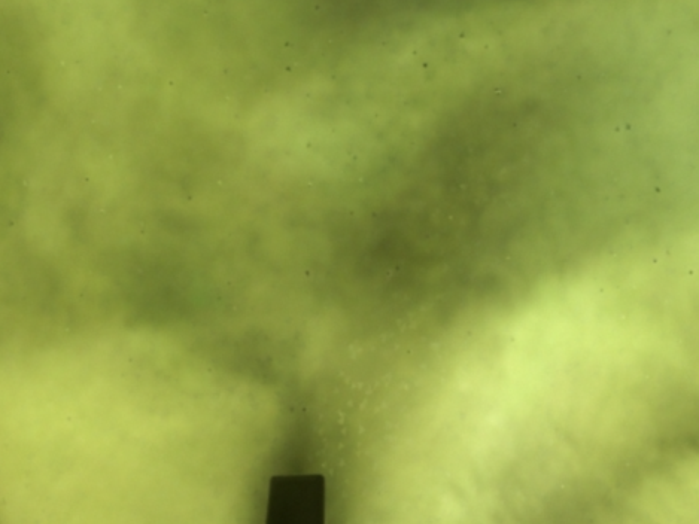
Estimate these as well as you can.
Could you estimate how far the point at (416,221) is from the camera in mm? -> 165 mm.
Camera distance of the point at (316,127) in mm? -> 164 mm.
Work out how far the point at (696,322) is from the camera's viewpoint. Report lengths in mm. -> 174 mm.
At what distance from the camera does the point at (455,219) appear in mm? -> 162 mm.
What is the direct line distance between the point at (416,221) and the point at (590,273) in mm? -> 23 mm.
